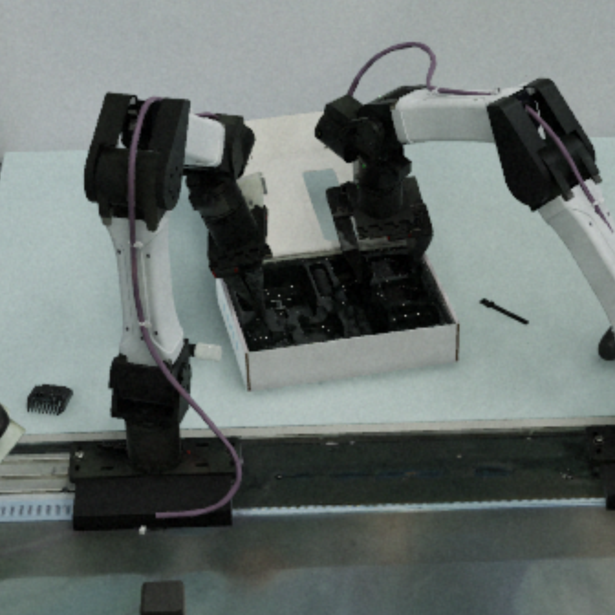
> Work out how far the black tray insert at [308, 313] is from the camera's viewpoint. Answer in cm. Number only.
272
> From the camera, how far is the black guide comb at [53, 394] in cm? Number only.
260
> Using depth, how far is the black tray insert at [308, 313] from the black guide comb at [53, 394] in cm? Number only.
35
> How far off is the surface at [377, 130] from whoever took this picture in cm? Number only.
256
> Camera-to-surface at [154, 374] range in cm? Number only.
239
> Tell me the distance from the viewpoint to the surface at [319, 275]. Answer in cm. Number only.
275
